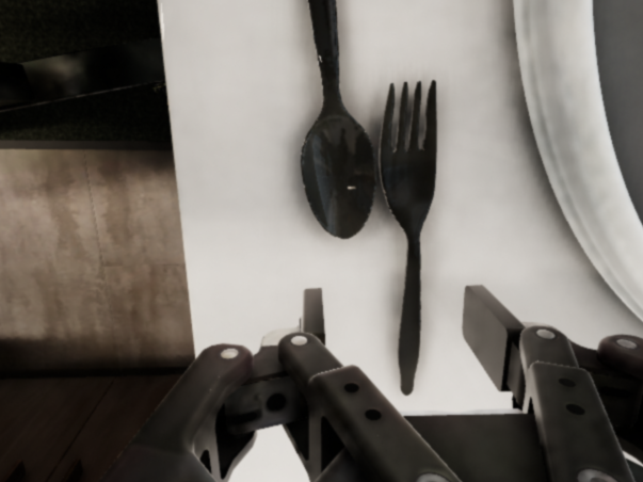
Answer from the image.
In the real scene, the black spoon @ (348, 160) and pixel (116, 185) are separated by ninety-nine centimetres, point to point.
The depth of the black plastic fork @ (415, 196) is eighteen centimetres.
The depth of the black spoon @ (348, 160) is eighteen centimetres.
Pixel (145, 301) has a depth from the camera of one hundred twelve centimetres.
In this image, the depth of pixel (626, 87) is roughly sixteen centimetres.
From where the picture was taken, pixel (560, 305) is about twenty-one centimetres away.
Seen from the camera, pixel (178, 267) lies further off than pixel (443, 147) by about ninety-one centimetres.
